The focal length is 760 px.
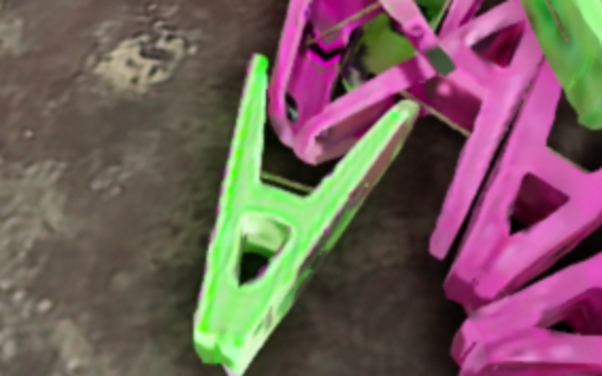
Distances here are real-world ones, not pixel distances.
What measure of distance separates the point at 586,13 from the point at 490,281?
4.6 cm

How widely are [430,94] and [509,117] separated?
17 mm

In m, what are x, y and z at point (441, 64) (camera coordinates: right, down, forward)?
(0.022, -0.019, 0.120)

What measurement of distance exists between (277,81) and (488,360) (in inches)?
2.26

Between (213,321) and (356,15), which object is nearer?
(213,321)

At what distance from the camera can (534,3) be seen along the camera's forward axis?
138 mm

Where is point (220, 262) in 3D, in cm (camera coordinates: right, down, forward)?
(-1.2, 1.1, 11.0)

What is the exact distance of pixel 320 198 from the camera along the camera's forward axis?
118mm

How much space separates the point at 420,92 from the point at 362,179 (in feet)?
0.099

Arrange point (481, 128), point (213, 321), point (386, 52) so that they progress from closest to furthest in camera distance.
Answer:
point (213, 321) → point (481, 128) → point (386, 52)

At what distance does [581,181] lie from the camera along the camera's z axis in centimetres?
12.4

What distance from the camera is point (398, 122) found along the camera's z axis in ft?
0.417

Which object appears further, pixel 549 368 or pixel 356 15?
pixel 356 15

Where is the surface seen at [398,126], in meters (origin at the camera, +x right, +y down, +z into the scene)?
(0.016, -0.010, 0.127)

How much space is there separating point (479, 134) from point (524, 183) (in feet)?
0.035

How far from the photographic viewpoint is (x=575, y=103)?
130mm

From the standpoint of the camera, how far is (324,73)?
0.146 m

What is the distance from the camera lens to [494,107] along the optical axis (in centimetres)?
13.1

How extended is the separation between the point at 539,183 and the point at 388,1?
3.8 centimetres

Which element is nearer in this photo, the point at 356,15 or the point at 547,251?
the point at 547,251

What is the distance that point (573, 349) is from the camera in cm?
10.8

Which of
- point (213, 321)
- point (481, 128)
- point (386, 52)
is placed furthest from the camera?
point (386, 52)

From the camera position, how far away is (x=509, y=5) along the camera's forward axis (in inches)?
5.65
